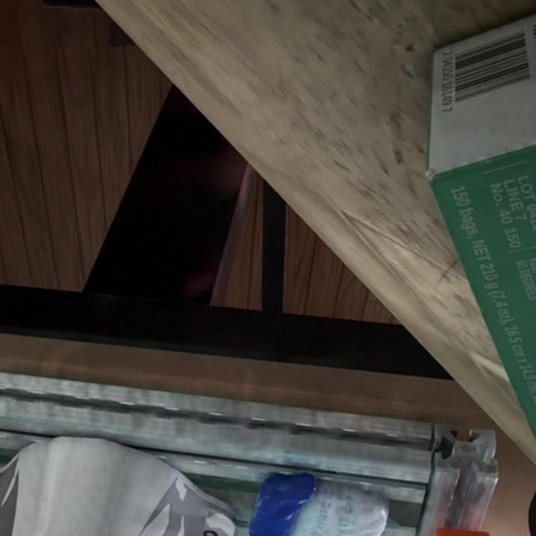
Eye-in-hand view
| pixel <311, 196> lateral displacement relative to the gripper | right: 3.1 cm |
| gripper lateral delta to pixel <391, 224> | right: 6.4 cm |
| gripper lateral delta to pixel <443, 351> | right: 9.8 cm |
